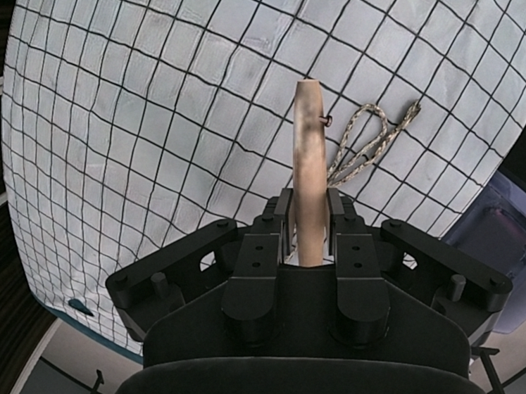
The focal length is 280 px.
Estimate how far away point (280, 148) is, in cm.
29.5
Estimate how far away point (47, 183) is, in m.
0.328
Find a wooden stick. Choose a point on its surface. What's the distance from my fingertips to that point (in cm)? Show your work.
Where the fingertips would meet: at (309, 208), depth ≈ 15.4 cm
Wooden stick: at (312, 107), depth ≈ 12.6 cm
Forward = object depth - fingertip depth = 12.6 - 15.4 = -2.8 cm
Right of the fingertips ≈ 0.0 cm
Down from the fingertips ≈ -4.9 cm
Total distance = sqrt(forward^2 + right^2 + down^2) = sqrt((-2.8)^2 + 0.0^2 + (-4.9)^2) = 5.6 cm
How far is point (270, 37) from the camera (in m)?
0.250
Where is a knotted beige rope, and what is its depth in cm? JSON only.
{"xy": [412, 113], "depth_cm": 27.0}
